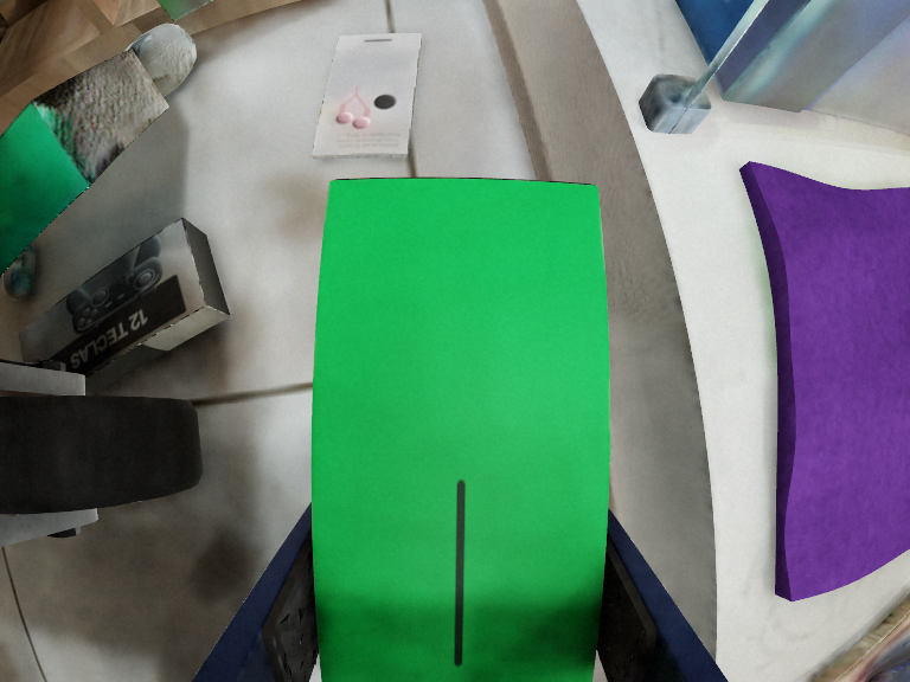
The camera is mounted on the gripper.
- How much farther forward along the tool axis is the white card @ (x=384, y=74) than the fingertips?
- 9.4 inches in the pointing direction.
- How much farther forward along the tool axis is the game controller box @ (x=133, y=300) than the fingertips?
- 6.1 inches in the pointing direction.
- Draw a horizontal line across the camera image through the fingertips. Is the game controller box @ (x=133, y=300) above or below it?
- The game controller box @ (x=133, y=300) appears above the fingertips in the camera image.
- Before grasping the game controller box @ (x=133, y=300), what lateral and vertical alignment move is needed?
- Move 8.5 inches to the left and 2.2 inches up to align with the game controller box @ (x=133, y=300).
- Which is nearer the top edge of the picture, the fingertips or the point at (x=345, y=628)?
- The fingertips are closer to the top edge than the point at (x=345, y=628).
